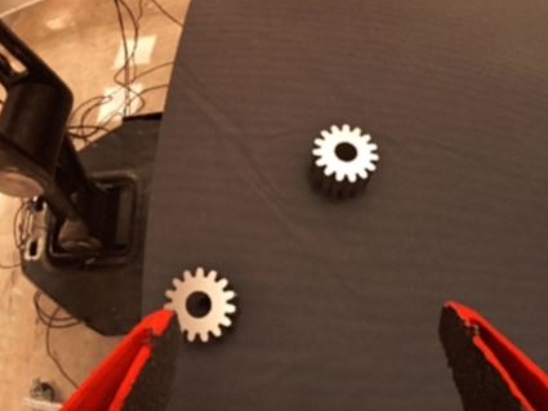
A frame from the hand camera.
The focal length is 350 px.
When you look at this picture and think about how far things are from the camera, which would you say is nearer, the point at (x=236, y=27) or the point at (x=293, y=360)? point at (x=293, y=360)
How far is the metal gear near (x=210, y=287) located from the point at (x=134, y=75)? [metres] 1.535
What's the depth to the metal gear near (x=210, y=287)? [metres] 0.192
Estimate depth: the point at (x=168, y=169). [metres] 0.250
